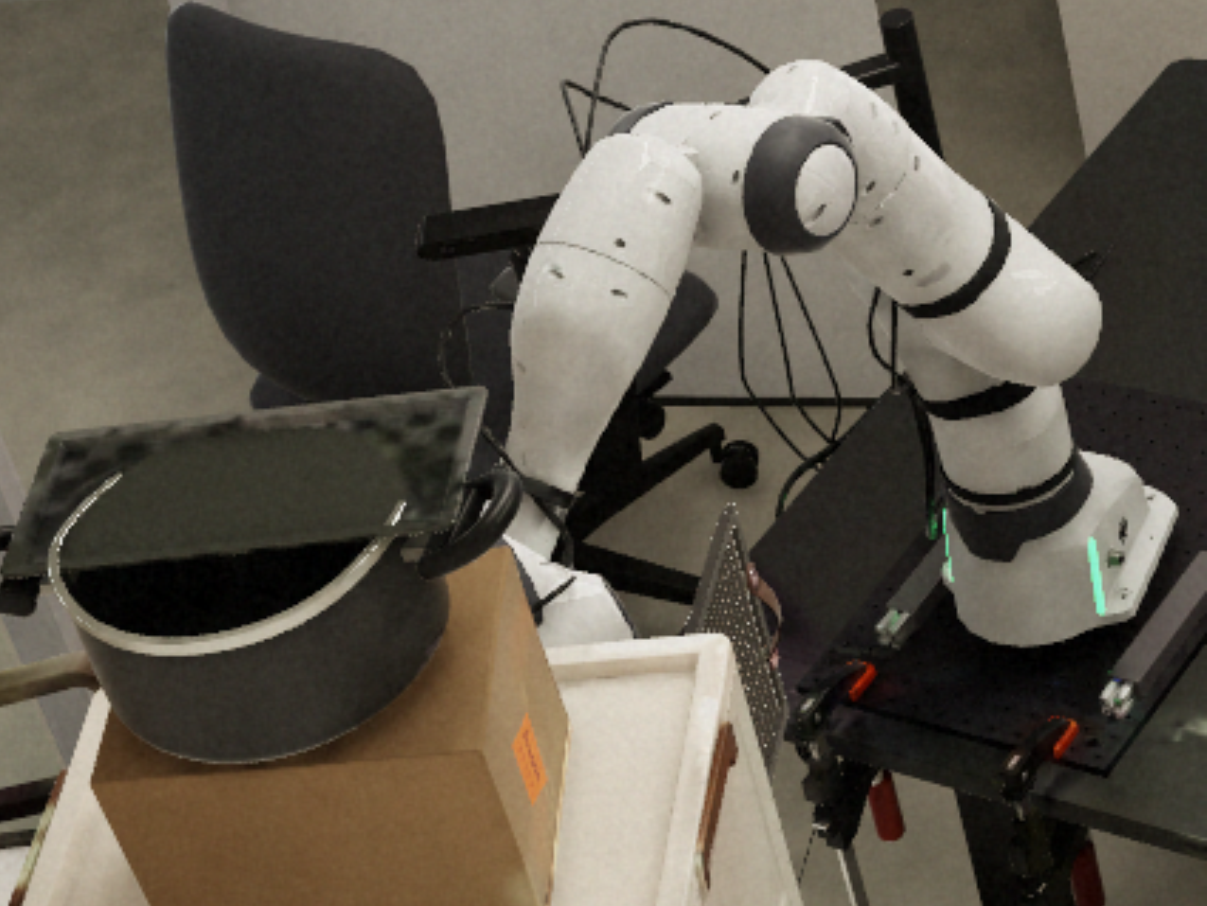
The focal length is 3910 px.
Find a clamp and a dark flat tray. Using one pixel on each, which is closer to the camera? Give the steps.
Clamp: at (1060, 870), depth ≈ 335.6 cm
Dark flat tray: at (248, 484), depth ≈ 247.8 cm
Depths: 247.8 < 335.6
Answer: dark flat tray
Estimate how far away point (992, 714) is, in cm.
337.1
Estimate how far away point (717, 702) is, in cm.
260.4
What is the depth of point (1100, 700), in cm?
331.9
